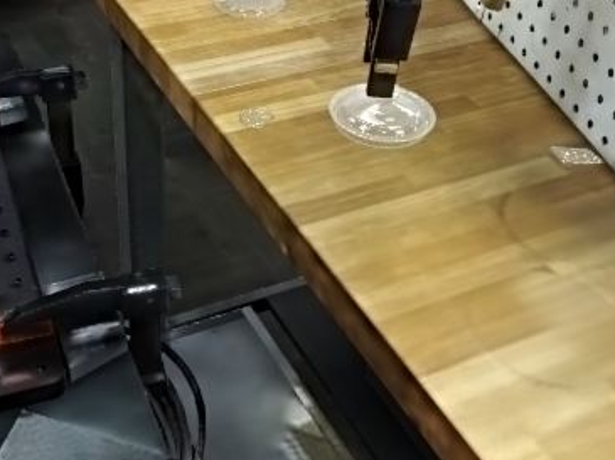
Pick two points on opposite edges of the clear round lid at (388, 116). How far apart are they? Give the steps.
True size ~ 9.2 cm
Endpoints: (330, 113), (436, 119)
Size in pixels = sqrt((436 - 330)**2 + (119 - 113)**2) = 106 px
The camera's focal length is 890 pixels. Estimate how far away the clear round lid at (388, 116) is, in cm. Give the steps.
Depth = focal length * true size / size in pixels = 890 * 9.2 / 106 = 77.2 cm
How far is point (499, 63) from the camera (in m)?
0.877
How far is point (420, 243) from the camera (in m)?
0.667
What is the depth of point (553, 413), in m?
0.550
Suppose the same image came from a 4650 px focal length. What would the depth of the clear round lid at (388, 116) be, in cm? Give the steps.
Depth = focal length * true size / size in pixels = 4650 * 9.2 / 106 = 403.6 cm
